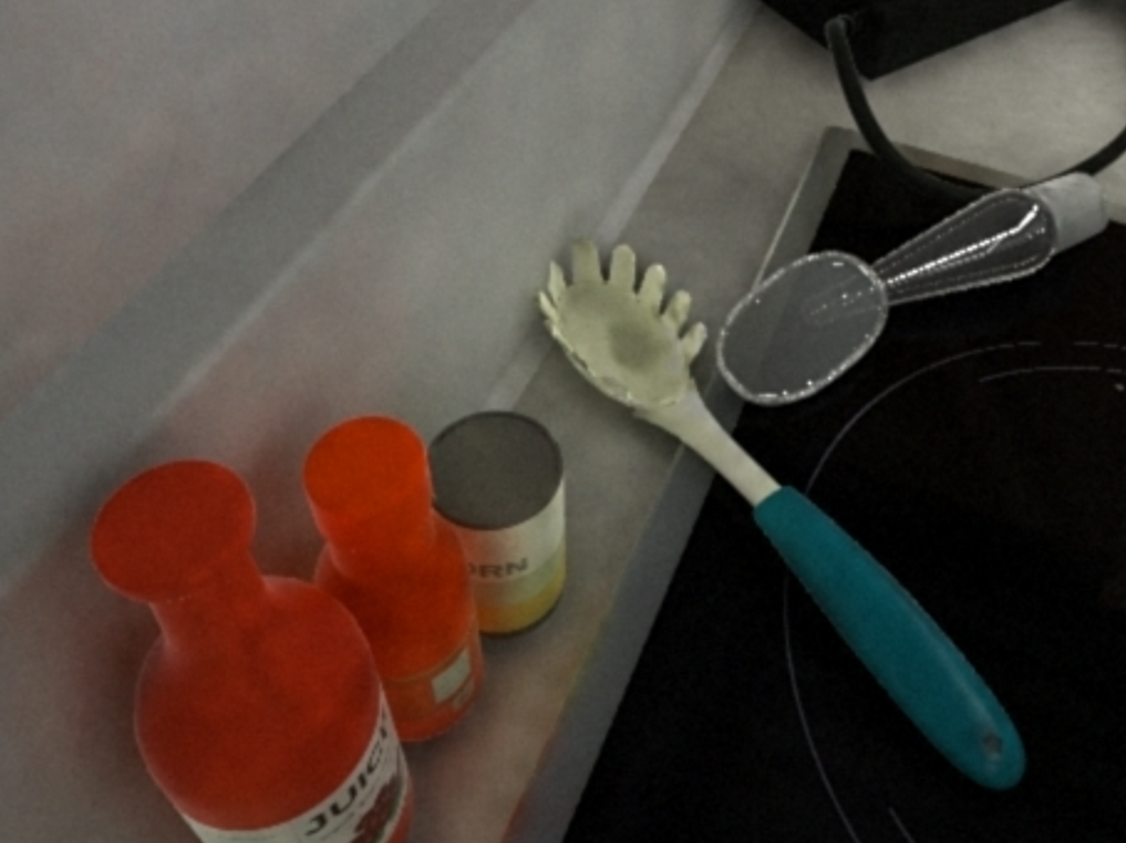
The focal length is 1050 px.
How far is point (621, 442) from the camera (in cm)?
26.7
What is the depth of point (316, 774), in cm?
15.1
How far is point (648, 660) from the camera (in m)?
0.222
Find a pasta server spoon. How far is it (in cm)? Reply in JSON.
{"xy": [586, 331], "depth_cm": 28.9}
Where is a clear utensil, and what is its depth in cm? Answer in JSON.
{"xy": [765, 343], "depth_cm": 27.3}
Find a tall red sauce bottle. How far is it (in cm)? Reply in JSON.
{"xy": [306, 740], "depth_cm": 14.7}
